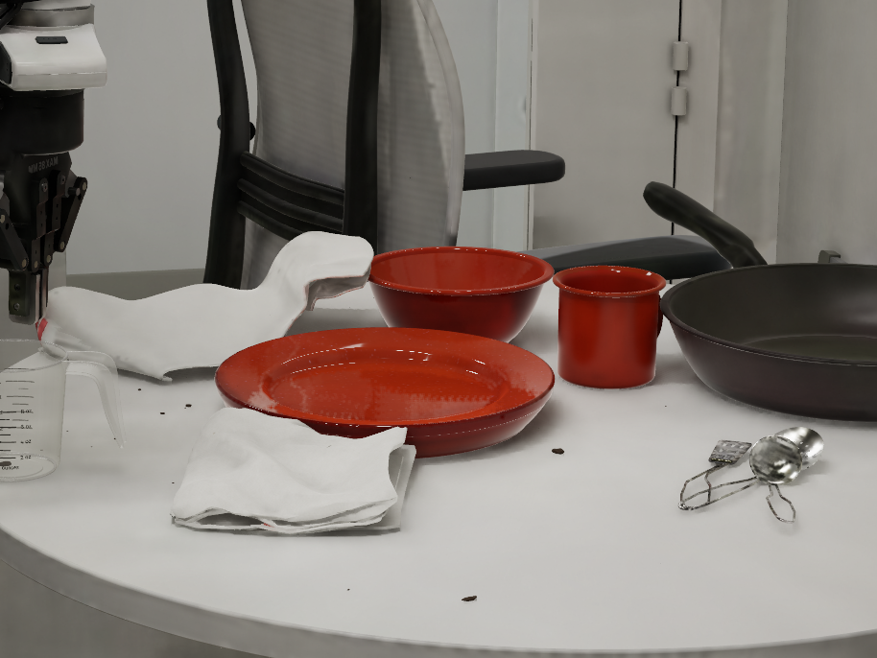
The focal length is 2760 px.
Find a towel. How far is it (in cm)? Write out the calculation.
Pixel: (271, 469)
Edges: (187, 463), (405, 490)
Apparent size = √((405 - 187)² + (490 - 463)²) = 220 px
Real size ≈ 15.6 cm
Depth = focal length · real size / apparent size = 2760 · 15.6 / 220 = 195.7 cm
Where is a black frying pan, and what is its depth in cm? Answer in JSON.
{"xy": [750, 312], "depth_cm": 237.2}
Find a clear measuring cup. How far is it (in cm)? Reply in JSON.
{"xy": [41, 374], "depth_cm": 194.6}
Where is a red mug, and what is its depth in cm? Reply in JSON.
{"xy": [623, 301], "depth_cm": 220.2}
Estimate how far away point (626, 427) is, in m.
2.127
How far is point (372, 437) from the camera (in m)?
1.981
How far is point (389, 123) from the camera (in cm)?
273.8
